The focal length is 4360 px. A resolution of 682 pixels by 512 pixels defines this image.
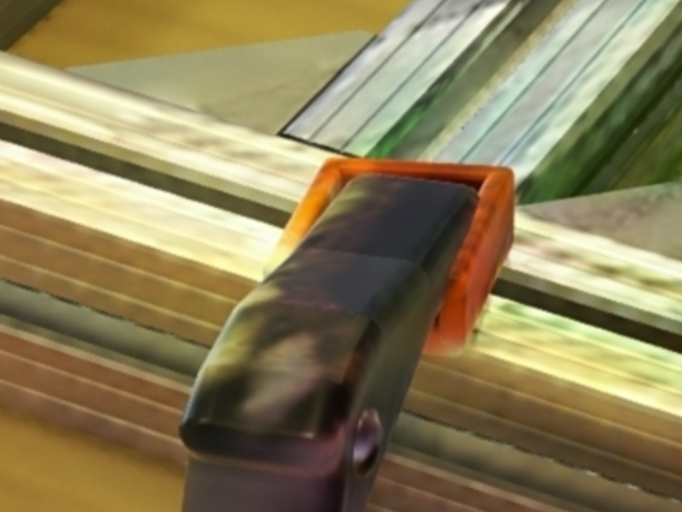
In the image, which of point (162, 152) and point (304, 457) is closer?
point (304, 457)

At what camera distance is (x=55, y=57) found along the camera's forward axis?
756 millimetres

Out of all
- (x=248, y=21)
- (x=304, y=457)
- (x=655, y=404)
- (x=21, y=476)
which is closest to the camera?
(x=304, y=457)

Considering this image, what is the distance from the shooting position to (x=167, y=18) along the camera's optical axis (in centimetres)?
77.0

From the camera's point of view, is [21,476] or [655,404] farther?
[21,476]

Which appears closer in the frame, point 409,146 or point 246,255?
point 246,255

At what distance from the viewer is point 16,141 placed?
677mm

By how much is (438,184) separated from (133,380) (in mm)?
59

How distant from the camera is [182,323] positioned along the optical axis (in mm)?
644

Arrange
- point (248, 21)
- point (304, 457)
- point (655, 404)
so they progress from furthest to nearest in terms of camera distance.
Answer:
point (248, 21) > point (655, 404) > point (304, 457)

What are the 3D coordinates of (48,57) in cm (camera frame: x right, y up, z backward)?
(-5.1, 3.4, -75.6)

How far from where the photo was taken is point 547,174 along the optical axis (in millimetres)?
670

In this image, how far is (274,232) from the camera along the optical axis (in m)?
0.644

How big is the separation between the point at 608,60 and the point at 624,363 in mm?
84

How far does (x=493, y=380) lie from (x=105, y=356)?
6.6cm

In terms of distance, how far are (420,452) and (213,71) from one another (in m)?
0.080

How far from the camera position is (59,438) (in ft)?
2.173

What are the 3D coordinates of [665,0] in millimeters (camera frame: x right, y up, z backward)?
(53, 41, -709)

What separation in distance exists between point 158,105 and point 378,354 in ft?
0.383

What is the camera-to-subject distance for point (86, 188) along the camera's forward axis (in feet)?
2.137

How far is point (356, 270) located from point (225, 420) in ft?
0.156

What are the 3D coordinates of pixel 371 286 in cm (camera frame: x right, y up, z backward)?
(0.4, -0.4, -58.2)

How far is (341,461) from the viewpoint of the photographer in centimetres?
55.2
